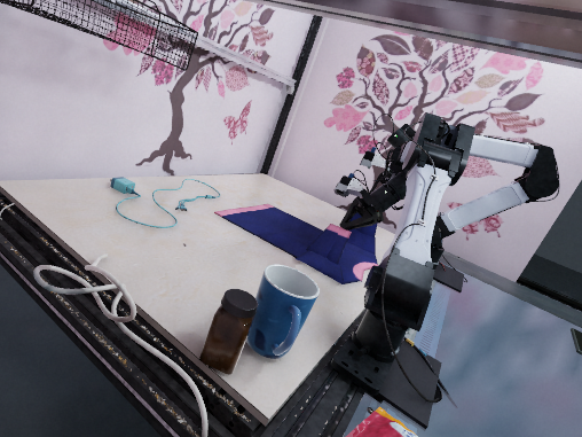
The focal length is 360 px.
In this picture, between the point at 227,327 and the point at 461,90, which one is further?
the point at 461,90

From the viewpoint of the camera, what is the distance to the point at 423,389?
0.561 m

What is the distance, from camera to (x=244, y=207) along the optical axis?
108.0cm

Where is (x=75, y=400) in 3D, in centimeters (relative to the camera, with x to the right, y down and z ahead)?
(-70.7, 59.7, 108.7)

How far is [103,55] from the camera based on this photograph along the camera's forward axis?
2.599 feet

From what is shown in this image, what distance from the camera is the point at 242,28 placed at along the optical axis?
1.174 m

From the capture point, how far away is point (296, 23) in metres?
1.428

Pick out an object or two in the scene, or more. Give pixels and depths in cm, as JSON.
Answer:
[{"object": "navy blue folded fabric", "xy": [338, 249], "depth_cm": 91.5}]

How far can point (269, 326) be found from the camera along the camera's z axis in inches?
18.62

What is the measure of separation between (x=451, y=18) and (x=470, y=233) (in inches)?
50.32

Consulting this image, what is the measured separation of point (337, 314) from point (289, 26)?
1.176 meters

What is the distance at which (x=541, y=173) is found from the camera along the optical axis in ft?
3.206

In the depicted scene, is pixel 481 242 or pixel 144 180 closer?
pixel 144 180

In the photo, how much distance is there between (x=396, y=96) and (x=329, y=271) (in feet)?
2.898

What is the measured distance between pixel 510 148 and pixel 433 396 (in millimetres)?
720

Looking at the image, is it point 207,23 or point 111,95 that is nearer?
point 111,95

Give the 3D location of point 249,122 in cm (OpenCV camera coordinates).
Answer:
(-18.3, -40.4, 147.8)

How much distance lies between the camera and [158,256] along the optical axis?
2.068 feet
